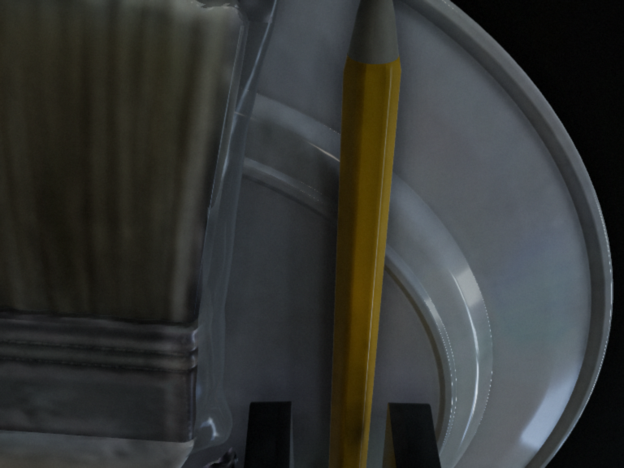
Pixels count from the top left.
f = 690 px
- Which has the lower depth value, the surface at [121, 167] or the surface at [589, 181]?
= surface at [121, 167]
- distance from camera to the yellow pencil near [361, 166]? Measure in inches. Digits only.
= 3.7
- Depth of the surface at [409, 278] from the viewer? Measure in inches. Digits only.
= 4.5
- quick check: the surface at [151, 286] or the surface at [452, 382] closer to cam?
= surface at [151, 286]
